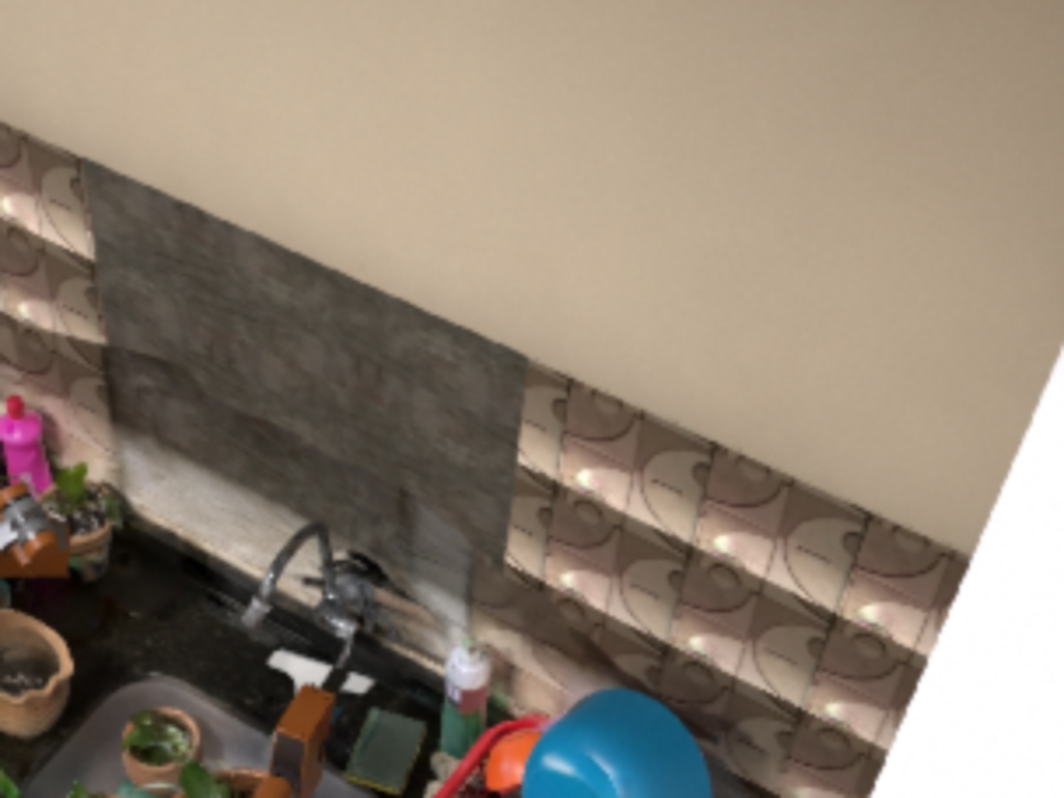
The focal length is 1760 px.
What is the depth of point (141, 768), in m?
2.473
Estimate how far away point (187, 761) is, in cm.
242.4
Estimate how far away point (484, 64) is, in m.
1.720
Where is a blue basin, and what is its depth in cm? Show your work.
Position in the image: (579, 796)
Opposite edges: (521, 785), (709, 785)
Apparent size = 709 - 521 = 188 px
True size ≈ 21.7 cm
Depth = focal length · true size / apparent size = 1760 · 21.7 / 188 = 203.1 cm
